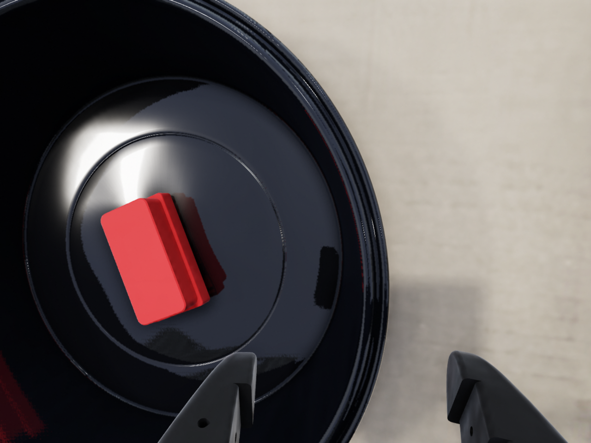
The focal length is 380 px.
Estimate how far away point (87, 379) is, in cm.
14.2
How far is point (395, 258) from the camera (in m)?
0.120
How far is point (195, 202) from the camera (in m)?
0.129
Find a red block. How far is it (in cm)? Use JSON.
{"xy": [163, 257], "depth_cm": 11.5}
